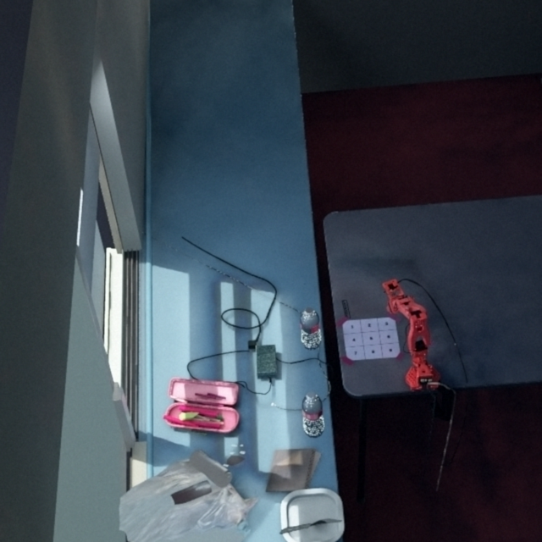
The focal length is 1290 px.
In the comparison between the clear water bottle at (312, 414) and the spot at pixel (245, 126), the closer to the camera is the clear water bottle at (312, 414).
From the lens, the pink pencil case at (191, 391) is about 4.32 m away.
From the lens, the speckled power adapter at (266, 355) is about 4.38 m away.
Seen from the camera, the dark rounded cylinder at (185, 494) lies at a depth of 3.93 m.
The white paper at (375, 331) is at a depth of 4.42 m.
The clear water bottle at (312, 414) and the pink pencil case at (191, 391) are 0.47 m apart.
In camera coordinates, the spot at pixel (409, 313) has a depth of 4.13 m.
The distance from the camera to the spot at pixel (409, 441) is 4.96 m.
